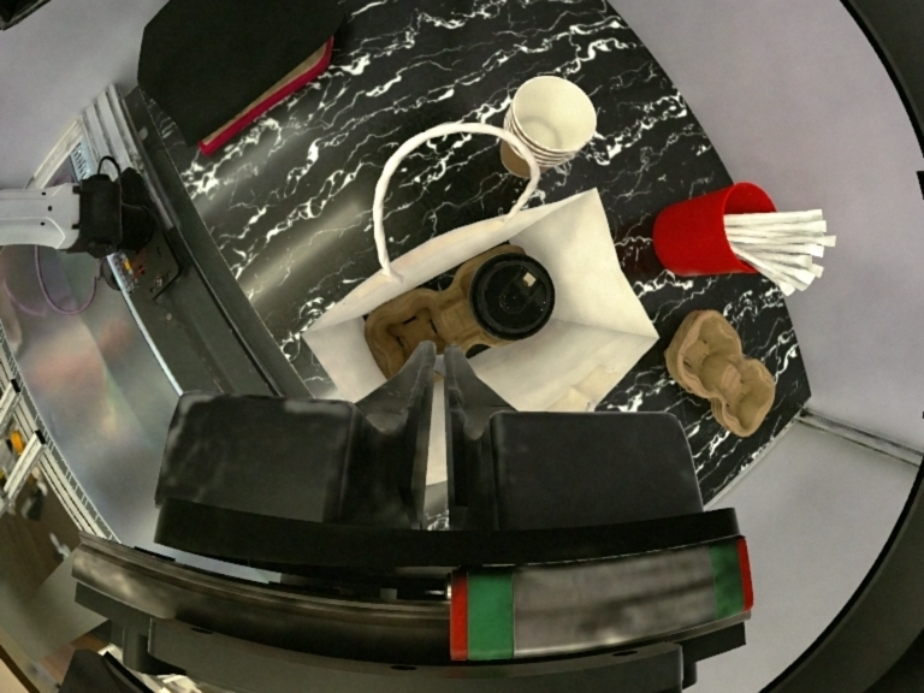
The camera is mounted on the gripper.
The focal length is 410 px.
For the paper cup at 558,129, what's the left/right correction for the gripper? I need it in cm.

Right 12.1 cm

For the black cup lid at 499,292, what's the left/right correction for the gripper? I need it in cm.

Right 4.4 cm

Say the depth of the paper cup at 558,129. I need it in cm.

42.5 cm

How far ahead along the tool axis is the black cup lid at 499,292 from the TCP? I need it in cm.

18.0 cm

